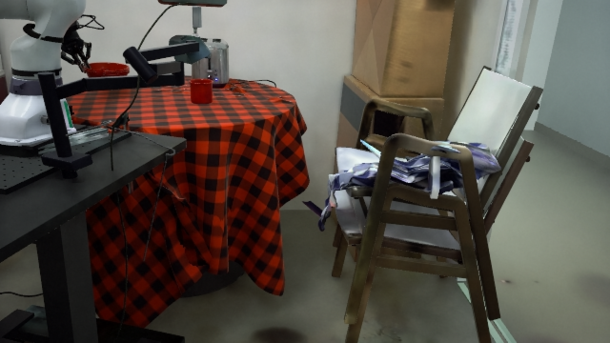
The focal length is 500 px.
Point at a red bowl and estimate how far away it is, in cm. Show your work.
Pixel: (114, 67)
Endpoints: (83, 67), (129, 67)
Size in pixels = 129 - 83 = 46 px
Actual size ~ 16.4 cm
Distance from the camera = focal length * actual size / size in pixels = 500 * 16.4 / 46 = 178.3 cm
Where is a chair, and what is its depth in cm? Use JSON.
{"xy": [490, 128], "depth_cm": 167.2}
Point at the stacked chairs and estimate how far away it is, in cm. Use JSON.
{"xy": [417, 235], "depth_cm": 172.2}
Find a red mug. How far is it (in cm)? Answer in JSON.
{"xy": [202, 93], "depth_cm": 184.2}
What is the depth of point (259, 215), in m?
1.781
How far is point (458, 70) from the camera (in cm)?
218.1
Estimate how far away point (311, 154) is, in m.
2.678
